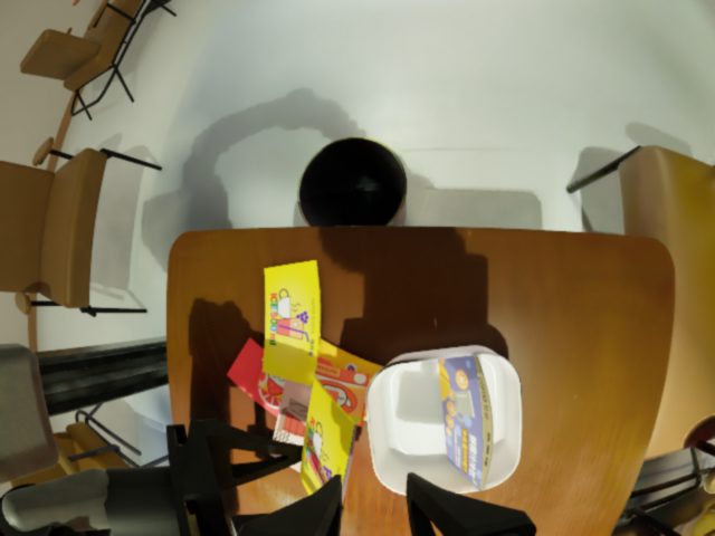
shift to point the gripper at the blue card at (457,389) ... 73 mm to the right / 11 mm up
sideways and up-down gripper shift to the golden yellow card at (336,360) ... 28 mm to the left / 24 mm up
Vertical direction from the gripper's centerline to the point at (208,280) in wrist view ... up
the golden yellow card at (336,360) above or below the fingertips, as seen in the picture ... above
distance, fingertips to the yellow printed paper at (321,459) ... 69 mm
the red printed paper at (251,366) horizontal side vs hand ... left
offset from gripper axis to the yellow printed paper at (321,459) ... 32 mm to the left / 21 mm down
